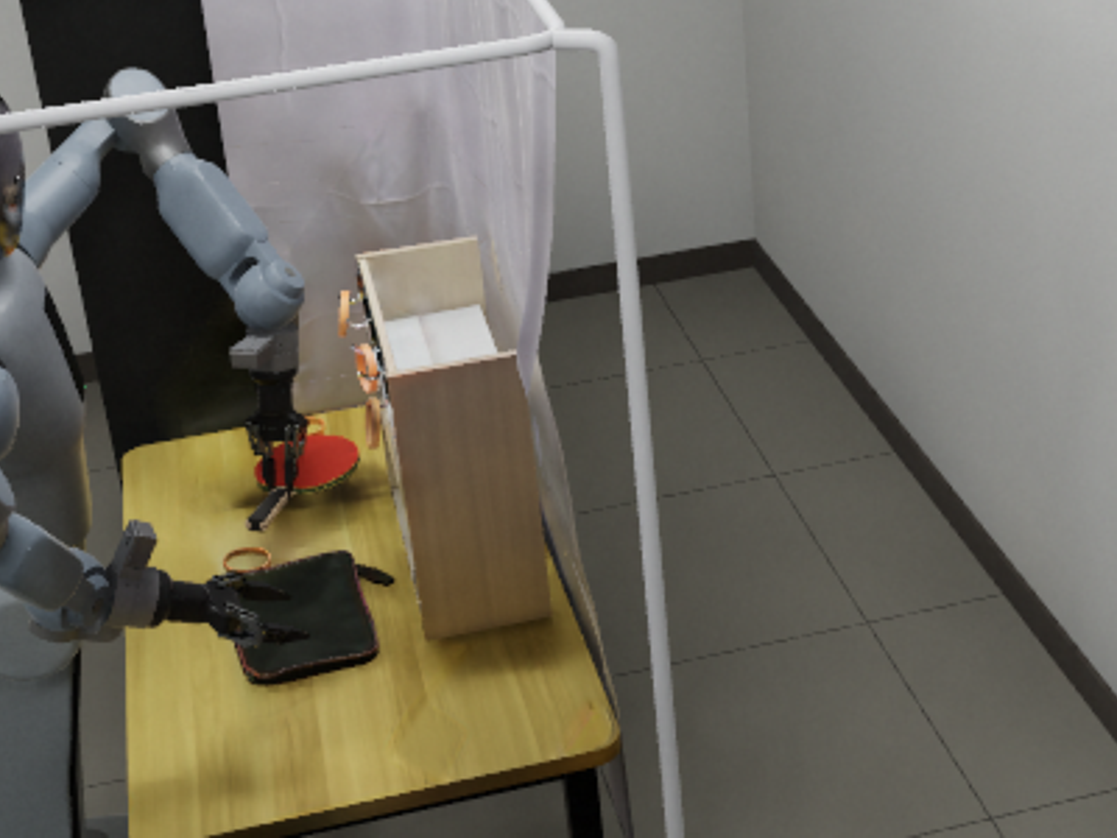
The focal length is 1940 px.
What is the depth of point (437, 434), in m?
2.491
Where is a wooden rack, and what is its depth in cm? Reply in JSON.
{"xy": [437, 495], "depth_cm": 252.4}
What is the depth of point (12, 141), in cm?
236.8
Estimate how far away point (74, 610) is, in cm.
223.2
